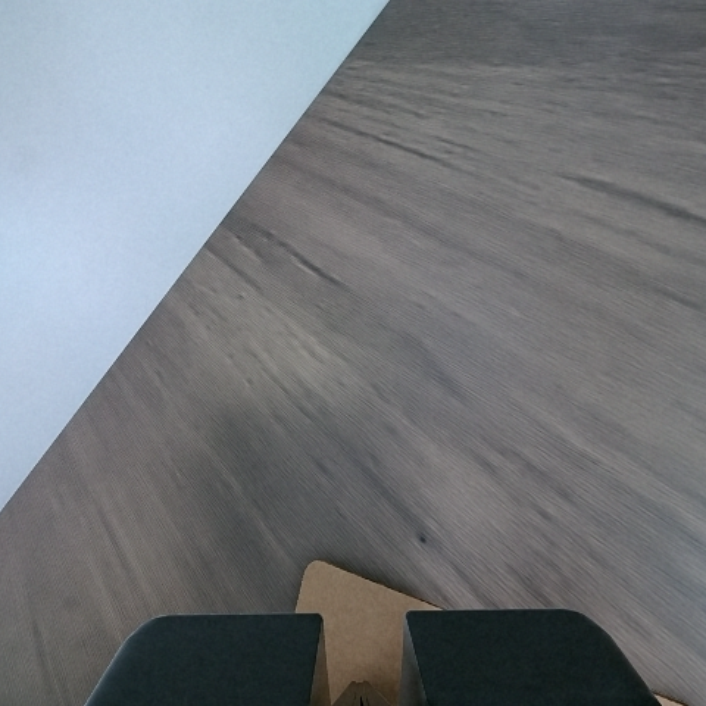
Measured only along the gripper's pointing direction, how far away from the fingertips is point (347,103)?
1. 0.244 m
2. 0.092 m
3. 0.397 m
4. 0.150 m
4. 0.150 m
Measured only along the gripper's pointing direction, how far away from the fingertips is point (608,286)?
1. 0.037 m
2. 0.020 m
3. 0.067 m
1. 0.037 m
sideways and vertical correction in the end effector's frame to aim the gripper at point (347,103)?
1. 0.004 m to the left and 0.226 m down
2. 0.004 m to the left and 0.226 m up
2. 0.004 m to the left and 0.226 m up
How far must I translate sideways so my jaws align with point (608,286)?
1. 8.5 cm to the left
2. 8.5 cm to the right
2. 8.5 cm to the right
